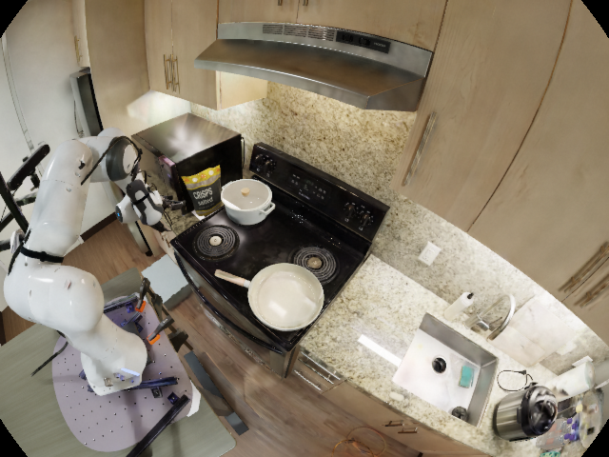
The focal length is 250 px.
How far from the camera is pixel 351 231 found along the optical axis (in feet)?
3.742

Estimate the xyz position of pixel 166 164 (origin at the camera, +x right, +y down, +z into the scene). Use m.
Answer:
(-0.670, -0.311, 1.041)

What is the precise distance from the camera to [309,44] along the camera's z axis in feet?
1.779

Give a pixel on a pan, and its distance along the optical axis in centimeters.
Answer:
[281,298], 94.0 centimeters

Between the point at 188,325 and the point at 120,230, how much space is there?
1.409 metres

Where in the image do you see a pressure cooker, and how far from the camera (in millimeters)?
(508, 415), 561 millimeters

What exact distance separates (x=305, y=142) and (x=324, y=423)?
1.715 meters

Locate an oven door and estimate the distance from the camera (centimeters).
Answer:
[241, 324], 101.7 centimeters

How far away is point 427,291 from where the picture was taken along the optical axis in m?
1.120

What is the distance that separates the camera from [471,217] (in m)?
0.536

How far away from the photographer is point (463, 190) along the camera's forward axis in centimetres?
51.8

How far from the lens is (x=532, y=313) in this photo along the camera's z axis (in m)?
0.746

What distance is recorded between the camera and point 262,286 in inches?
38.10

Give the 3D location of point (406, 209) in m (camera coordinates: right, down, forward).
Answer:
(0.434, -0.079, 0.986)

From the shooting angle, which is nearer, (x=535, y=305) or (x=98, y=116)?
(x=535, y=305)

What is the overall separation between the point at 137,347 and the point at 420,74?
94.5 centimetres

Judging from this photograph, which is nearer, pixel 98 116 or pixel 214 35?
pixel 214 35

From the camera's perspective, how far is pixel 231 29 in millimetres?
644

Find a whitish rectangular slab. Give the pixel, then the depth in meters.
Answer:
(527, 349), 0.782 meters

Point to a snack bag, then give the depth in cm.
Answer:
(202, 190), 117.3 cm

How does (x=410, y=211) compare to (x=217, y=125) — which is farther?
(x=217, y=125)

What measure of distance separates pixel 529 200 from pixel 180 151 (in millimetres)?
1403
